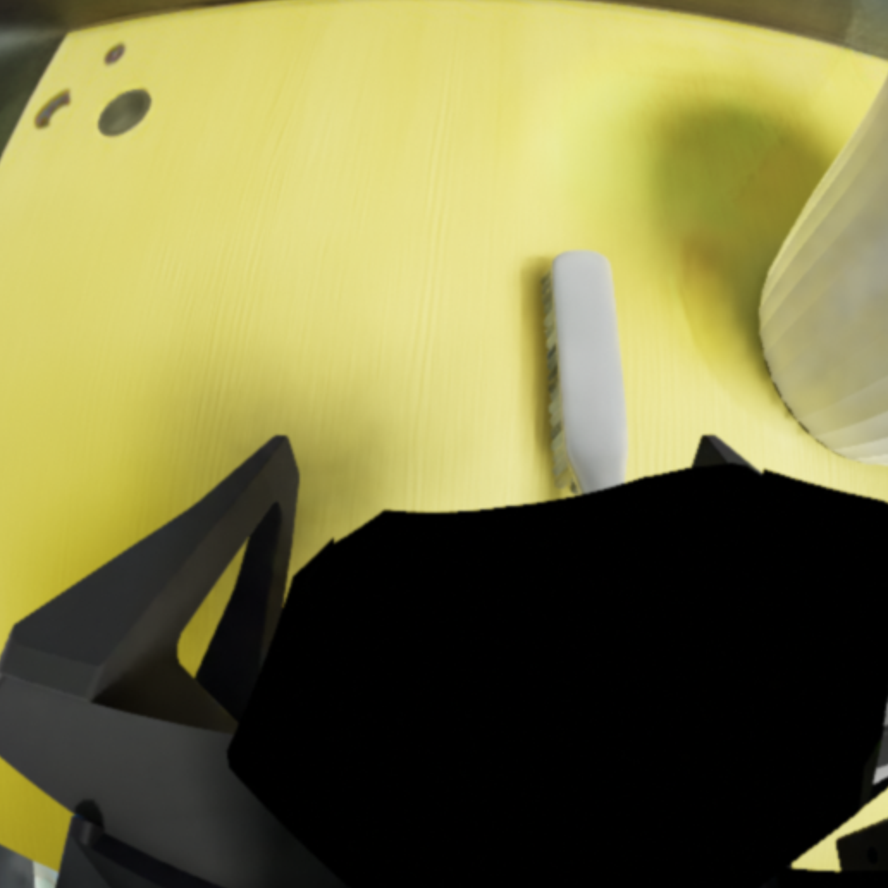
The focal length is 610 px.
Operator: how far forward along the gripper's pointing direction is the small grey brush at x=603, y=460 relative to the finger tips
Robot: In the gripper's forward direction, the gap from the tips to the small grey brush measures 11.6 cm.
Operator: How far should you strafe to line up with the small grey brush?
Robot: The left/right gap between the gripper fingers and the small grey brush measures 5.8 cm to the right.
